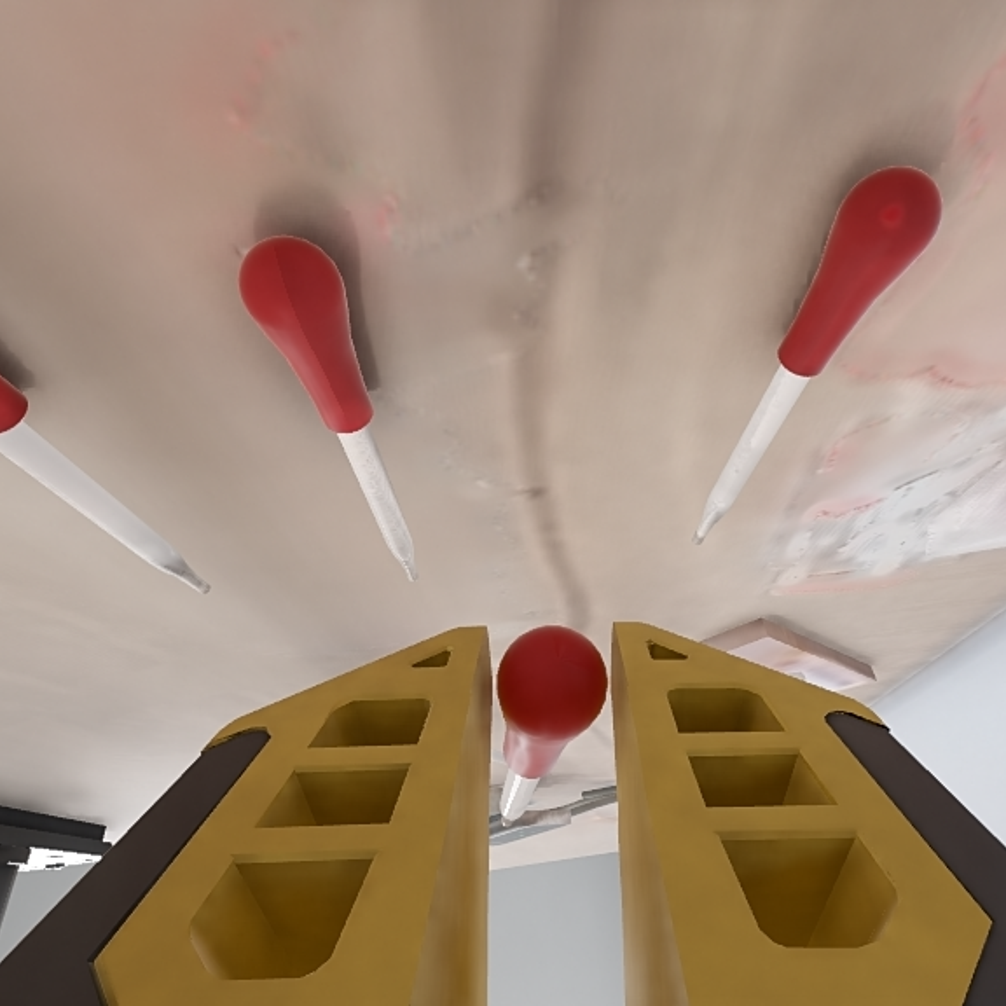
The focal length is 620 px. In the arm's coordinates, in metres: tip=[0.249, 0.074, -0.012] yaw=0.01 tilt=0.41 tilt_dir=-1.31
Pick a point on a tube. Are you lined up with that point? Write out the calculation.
Tube: pixel (48, 458)
Where the gripper would land: (514, 358)
Offset right in the picture ≈ -0.095 m
Offset up in the picture ≈ -0.008 m
Picture right, in the arm's axes = (cos(yaw), sin(yaw)) = (cos(0.01), sin(0.01)) = (1.000, 0.010)
Picture up, in the arm's axes = (-sin(yaw), cos(yaw)) = (-0.010, 1.000)
Move = offset right × picture right + offset up × picture up = -0.095 × (1.000, 0.010) + (-0.008) × (-0.010, 1.000) = (-0.095, -0.009) m
Goal = tip + move = (0.249, 0.074) + (-0.095, -0.009) = (0.154, 0.065) m
Length of the move = √((-0.095)² + (-0.009)²) = 0.095 m
Lined up (within 0.02 m)? 0.095 ≥ 0.02, so no
